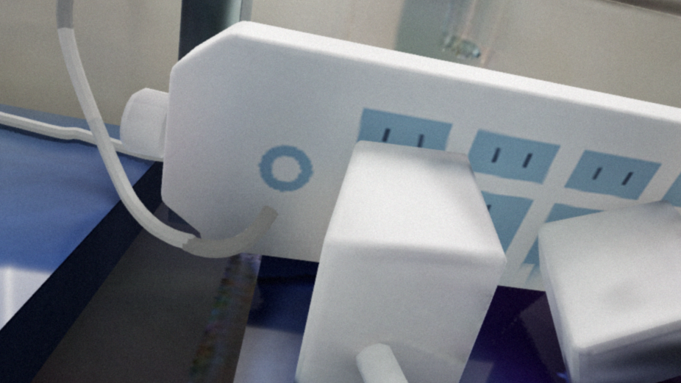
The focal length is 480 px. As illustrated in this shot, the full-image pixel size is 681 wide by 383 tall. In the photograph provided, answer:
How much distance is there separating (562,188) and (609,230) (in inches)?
0.85

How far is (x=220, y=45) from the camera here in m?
0.143

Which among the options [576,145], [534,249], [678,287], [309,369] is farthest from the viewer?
[534,249]

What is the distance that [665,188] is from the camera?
0.178m

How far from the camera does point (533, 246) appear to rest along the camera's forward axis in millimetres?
190

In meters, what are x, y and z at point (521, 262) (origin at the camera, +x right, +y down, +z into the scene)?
(0.072, 0.028, 0.194)

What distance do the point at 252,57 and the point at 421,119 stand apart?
0.057 m

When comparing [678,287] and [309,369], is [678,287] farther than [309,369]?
Yes

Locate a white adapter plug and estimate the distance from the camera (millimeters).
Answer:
(387, 286), 107 millimeters

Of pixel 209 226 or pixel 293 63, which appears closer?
pixel 293 63

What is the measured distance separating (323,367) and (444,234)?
0.138ft

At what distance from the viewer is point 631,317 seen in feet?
0.454

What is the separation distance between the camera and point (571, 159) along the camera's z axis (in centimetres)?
16.9

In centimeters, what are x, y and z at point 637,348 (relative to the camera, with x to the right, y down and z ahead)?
(8.3, 4.4, 13.6)

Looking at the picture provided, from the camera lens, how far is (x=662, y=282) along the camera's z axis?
147 mm

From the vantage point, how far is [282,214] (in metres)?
0.174

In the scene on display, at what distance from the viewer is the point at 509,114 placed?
0.159 meters

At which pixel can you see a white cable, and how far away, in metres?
(191,242), 0.169 metres
